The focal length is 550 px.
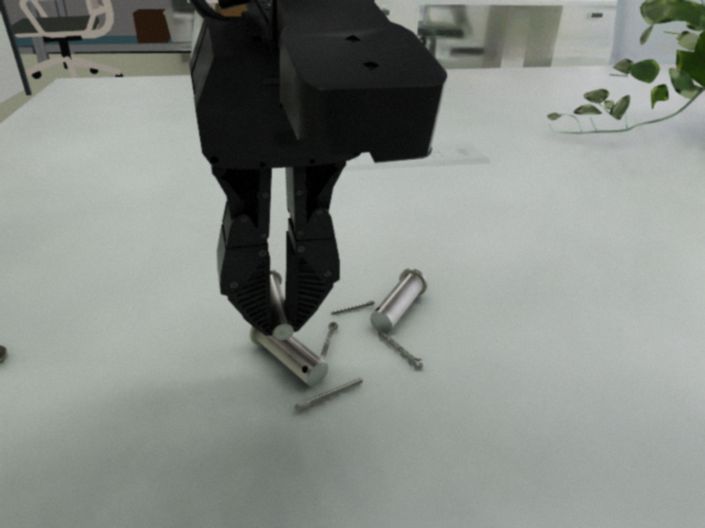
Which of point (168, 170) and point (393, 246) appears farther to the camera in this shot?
point (168, 170)

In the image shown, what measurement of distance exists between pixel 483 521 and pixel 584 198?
1.610 ft

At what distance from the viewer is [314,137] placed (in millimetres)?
172

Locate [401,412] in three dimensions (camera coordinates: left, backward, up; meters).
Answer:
(-0.033, -0.368, -0.099)

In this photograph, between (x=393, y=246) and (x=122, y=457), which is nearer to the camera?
(x=122, y=457)

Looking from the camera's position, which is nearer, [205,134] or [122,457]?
[205,134]

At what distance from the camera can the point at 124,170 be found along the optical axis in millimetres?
739

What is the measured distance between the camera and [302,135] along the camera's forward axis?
17.5 centimetres

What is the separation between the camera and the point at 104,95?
42.66 inches

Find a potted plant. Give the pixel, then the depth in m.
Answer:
(686,70), 0.830 m

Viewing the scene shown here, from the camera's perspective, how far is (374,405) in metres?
0.373

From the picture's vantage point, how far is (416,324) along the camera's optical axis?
17.79 inches

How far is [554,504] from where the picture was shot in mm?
309

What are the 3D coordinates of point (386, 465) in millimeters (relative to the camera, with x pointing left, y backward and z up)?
(-20, -331, -121)

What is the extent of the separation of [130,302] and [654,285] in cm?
47.2

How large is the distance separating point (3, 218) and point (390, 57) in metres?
0.588

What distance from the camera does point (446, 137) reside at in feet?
2.894

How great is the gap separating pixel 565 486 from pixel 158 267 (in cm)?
39.2
